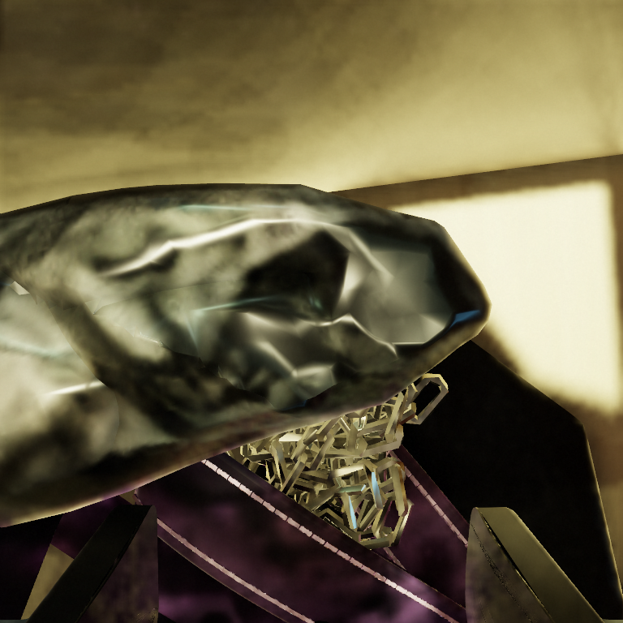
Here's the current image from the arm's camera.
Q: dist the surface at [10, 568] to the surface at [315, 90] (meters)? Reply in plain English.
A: The straight-line distance between the surface at [10, 568] and the surface at [315, 90] is 0.124 meters.
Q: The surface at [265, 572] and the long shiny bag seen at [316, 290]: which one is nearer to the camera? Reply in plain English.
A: Between the long shiny bag seen at [316, 290] and the surface at [265, 572], the nearer to the camera turns out to be the long shiny bag seen at [316, 290].
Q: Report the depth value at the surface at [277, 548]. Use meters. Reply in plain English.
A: The surface at [277, 548] appears at a camera distance of 0.122 meters.
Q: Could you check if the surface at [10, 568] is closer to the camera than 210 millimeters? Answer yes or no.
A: Yes
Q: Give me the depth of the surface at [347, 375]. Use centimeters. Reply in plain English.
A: Seen from the camera, the surface at [347, 375] lies at a depth of 9.6 centimeters.
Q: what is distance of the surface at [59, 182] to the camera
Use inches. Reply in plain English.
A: The surface at [59, 182] has a depth from the camera of 3.8 inches.
